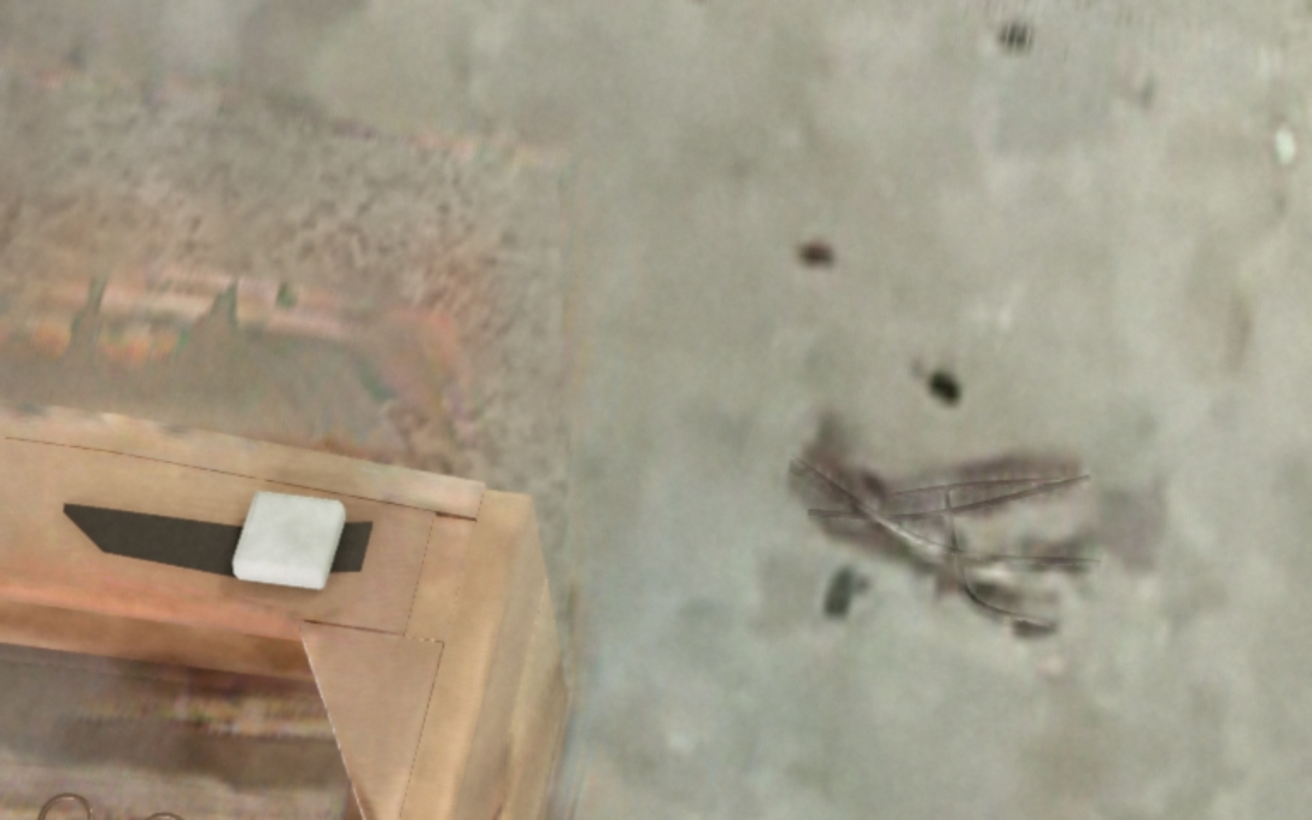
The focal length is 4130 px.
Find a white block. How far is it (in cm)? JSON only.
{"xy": [318, 527], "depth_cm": 203.9}
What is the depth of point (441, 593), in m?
2.03
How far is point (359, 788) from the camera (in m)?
1.97
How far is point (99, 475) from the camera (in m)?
2.08
